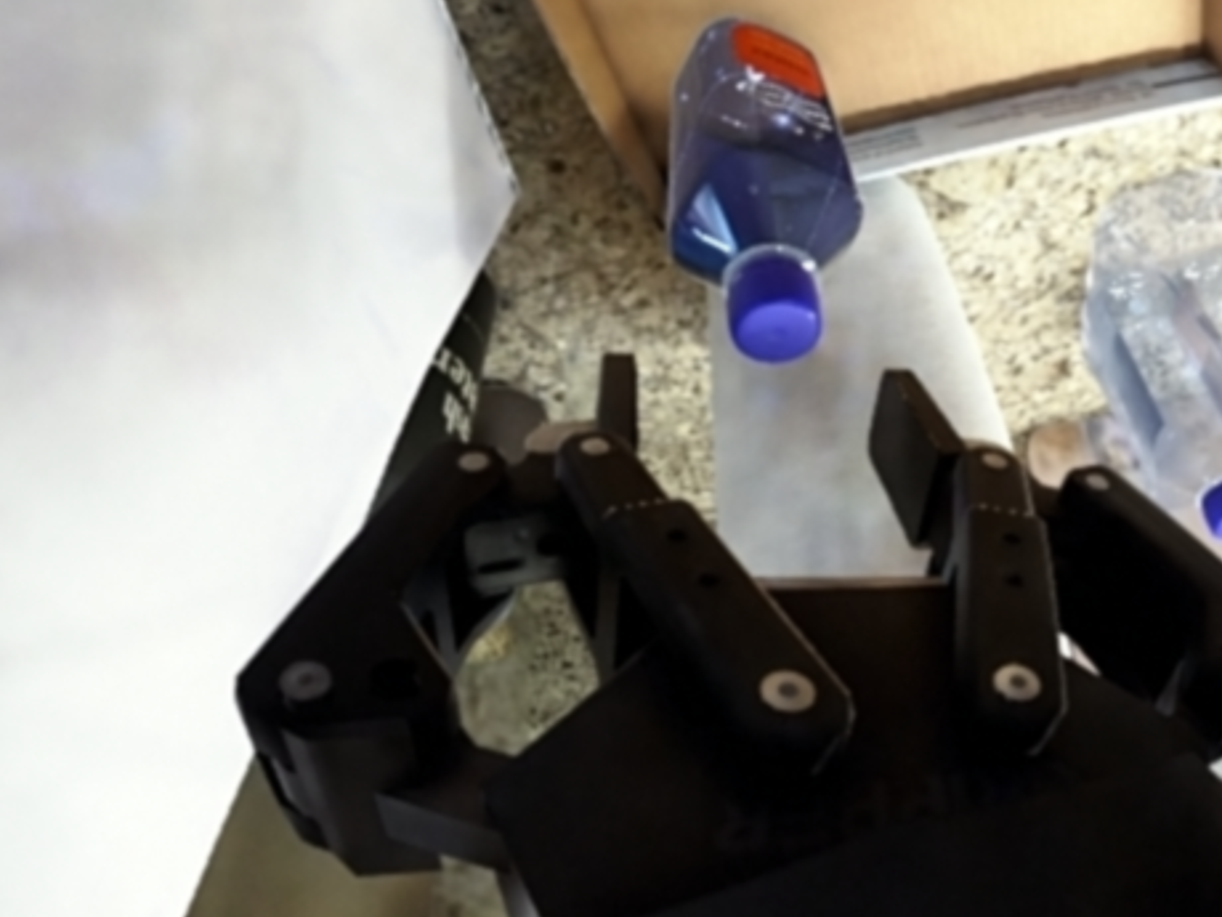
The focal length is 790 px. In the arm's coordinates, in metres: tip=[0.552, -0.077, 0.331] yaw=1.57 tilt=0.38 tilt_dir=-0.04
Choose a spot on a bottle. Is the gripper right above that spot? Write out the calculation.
Bottle: pixel (742, 112)
Where the gripper would land: (708, 4)
Gap right in the picture ~ 0.008 m
Gap up in the picture ~ -0.003 m
Picture right, in the arm's axes = (cos(yaw), sin(yaw)) = (cos(1.57), sin(1.57)) = (0.001, 1.000)
Picture up, in the arm's axes = (-sin(yaw), cos(yaw)) = (-1.000, 0.001)
Move = gap right * picture right + gap up * picture up = 0.008 * (0.001, 1.000) + (-0.003) * (-1.000, 0.001) = (0.003, 0.008) m
Target = tip + move = (0.552, -0.077) + (0.003, 0.008) = (0.555, -0.069) m
Length of the move = sqrt(0.003**2 + 0.008**2) = 0.009 m
Lined up (within 0.02 m)? 0.009 < 0.02, so yes
